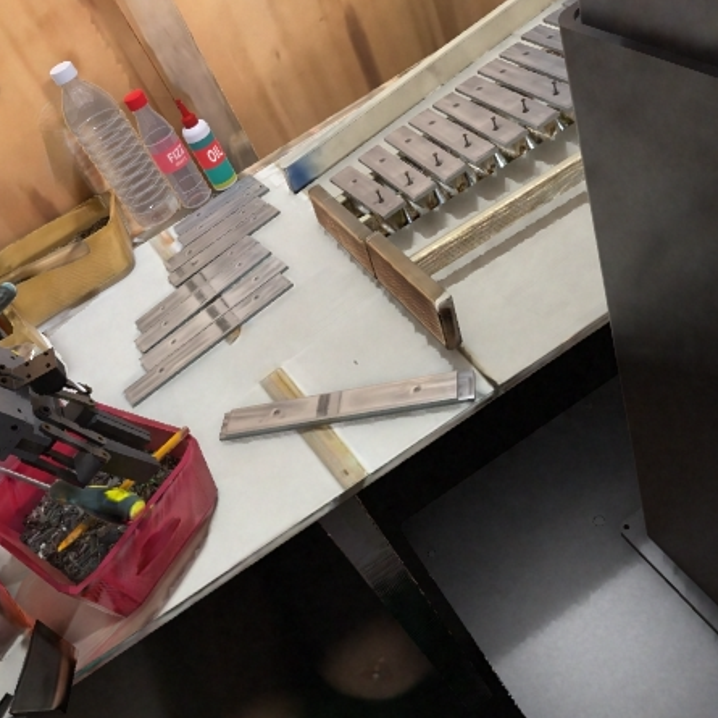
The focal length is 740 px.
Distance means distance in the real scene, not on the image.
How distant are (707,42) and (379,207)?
1.694ft

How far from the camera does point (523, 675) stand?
74.2 centimetres

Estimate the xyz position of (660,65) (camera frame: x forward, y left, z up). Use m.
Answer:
(0.342, -0.140, 0.136)

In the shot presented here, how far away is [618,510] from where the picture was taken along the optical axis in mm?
821

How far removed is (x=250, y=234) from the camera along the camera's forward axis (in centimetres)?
97.6

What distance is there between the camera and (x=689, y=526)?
2.137 feet

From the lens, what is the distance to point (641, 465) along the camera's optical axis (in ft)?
2.20

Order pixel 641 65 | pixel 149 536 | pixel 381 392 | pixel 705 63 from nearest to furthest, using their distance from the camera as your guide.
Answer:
pixel 705 63 < pixel 641 65 < pixel 149 536 < pixel 381 392

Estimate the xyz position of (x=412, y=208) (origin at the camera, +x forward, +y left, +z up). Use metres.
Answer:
(0.838, -0.060, 0.170)

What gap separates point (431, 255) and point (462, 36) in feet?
1.53

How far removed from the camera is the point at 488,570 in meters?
0.83

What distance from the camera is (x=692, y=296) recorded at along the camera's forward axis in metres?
0.43

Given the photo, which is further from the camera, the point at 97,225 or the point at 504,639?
the point at 97,225

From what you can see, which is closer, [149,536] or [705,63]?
[705,63]

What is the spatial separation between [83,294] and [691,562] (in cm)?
82.5

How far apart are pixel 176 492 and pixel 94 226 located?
61.7cm

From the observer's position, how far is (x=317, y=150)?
0.99m
